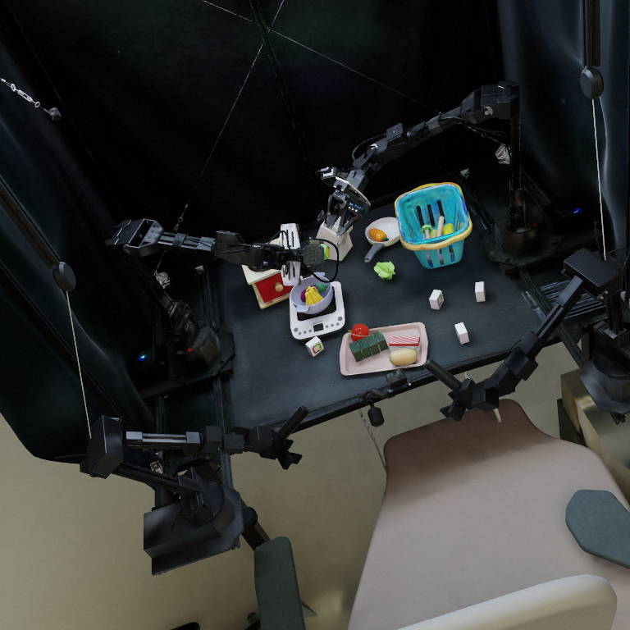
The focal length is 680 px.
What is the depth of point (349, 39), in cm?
184.6
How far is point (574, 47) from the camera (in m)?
1.50
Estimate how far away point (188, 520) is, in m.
1.45
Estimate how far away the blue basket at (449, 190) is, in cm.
181.3
